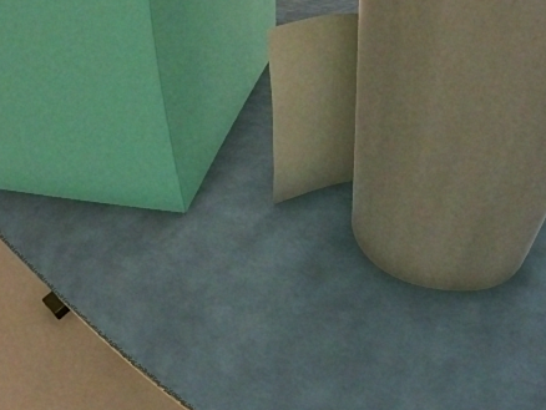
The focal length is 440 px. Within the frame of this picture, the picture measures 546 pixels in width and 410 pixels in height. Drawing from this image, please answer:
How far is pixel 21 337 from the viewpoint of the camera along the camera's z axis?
0.946 meters

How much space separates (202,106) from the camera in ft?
0.534

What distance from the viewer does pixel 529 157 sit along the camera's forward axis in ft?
0.296

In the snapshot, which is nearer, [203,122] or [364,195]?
[364,195]

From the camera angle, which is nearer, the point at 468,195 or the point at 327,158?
the point at 468,195

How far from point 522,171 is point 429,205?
2.6 cm

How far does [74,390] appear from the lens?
2.782ft

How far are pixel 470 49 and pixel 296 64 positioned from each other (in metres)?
0.062

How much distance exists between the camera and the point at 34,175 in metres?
0.165

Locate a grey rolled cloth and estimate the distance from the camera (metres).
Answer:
[511, 25], 0.070 metres

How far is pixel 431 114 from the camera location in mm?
91

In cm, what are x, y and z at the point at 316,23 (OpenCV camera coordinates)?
(1.2, -5.3, 12.1)

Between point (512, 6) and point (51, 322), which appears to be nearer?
point (512, 6)

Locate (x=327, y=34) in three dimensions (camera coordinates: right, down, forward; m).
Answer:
(0.016, -0.051, 0.125)

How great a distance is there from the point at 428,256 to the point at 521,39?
0.225ft

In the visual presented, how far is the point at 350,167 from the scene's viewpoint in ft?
0.543

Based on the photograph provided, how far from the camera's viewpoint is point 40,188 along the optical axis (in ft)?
0.556
